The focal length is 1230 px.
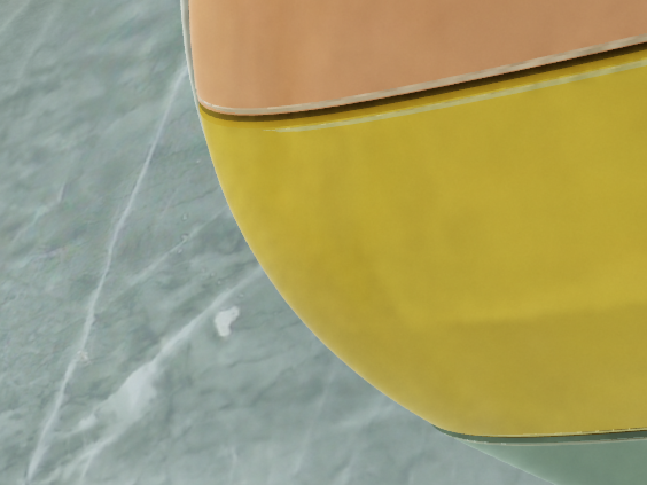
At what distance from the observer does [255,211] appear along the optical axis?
0.498 feet

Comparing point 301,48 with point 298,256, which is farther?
point 298,256

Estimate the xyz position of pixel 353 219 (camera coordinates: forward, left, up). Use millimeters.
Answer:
(147, -4, 3)

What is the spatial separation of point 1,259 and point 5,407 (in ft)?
0.197

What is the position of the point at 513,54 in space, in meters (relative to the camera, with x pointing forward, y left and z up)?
(0.123, -0.019, 0.018)

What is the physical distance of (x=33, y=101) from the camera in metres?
0.453

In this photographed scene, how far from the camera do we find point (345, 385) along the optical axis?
0.329 metres

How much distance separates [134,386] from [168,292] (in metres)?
0.032

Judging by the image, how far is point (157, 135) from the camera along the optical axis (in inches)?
16.30

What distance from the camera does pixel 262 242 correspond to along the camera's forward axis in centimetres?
15.8

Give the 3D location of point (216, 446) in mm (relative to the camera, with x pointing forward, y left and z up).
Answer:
(335, 29, -56)

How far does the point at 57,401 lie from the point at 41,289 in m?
0.046

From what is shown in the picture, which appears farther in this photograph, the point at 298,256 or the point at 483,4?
the point at 298,256

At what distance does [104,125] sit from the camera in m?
0.428

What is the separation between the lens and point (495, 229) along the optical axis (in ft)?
0.477

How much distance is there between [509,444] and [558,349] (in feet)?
0.114

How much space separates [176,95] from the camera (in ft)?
1.383

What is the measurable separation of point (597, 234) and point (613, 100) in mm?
23

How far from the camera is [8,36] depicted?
0.482 meters

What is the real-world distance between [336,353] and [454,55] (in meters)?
0.069
